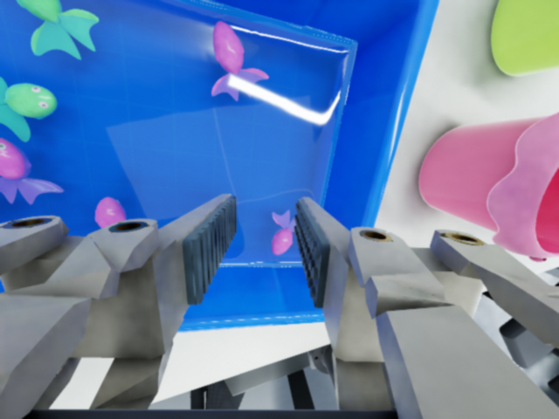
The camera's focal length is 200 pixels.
gripper to the spot at (369, 70) move?? left right up down fwd back right by 6.3 cm, up by 8.0 cm and forward by 4.0 cm
How far sideways must you move the gripper to be aligned with the pink toy fish near (278, 245)? right by 0.7 cm
distance gripper fingertips→the green toy fish near (45, 11)? 14.7 cm
